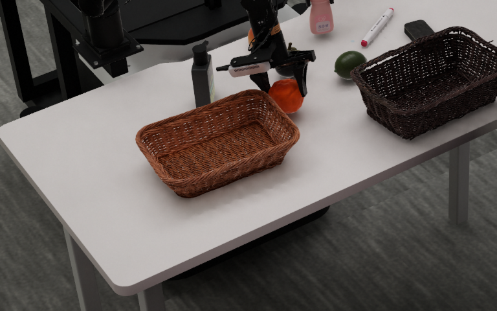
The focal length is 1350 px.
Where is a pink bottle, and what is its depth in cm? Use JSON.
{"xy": [322, 18], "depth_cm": 301.3}
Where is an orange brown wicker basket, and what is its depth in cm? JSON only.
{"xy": [203, 180], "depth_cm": 258.8}
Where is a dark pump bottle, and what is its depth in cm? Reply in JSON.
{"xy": [202, 57], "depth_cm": 280.4}
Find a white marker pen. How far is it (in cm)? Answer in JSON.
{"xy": [380, 25], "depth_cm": 304.6}
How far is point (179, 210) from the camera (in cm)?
261.4
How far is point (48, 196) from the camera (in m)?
2.68
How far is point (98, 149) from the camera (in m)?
2.79
